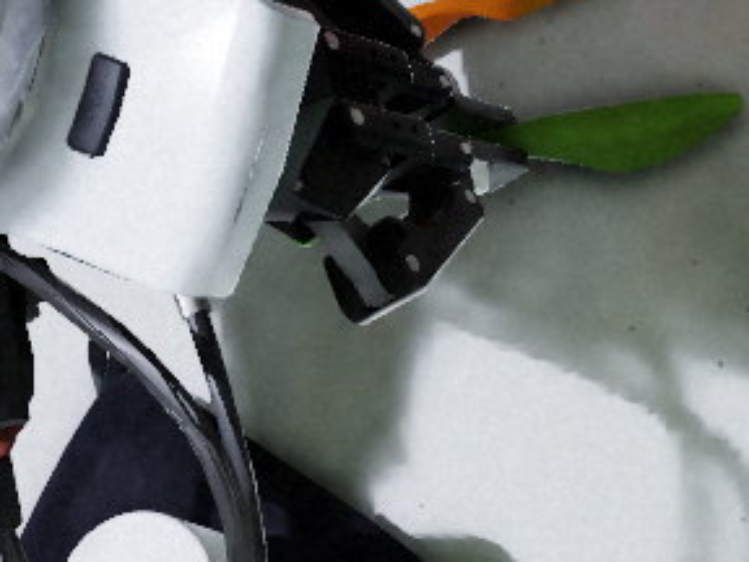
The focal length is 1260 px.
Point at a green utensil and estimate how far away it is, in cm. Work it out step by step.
Position in the image: (607, 139)
Edges: (606, 106), (615, 171)
Span in the image = sqrt((615 - 606)^2 + (171 - 106)^2) = 66 px
Physical span: about 2.4 cm
Distance from the camera = focal length * physical span / span in the image = 1260 * 2.4 / 66 = 45.8 cm
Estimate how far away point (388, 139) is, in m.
0.373
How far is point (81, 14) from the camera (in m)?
0.257
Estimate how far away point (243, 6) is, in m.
0.245
